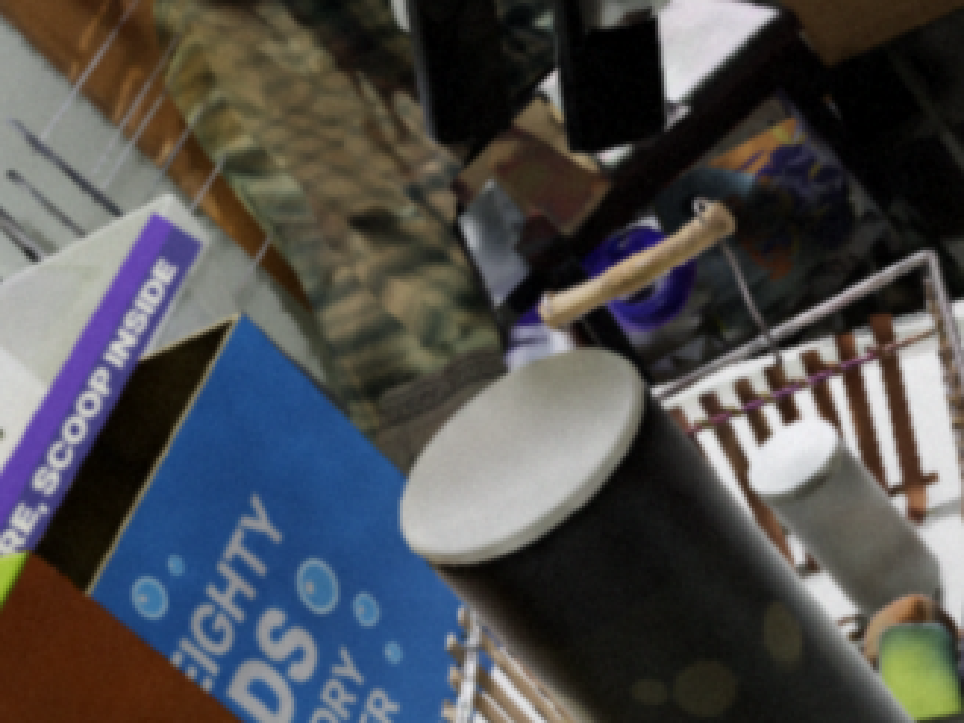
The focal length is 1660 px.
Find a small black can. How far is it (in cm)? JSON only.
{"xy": [536, 521], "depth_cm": 22.4}
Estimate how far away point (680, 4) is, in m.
1.81
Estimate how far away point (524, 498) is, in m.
0.23
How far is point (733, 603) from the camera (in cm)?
23.8
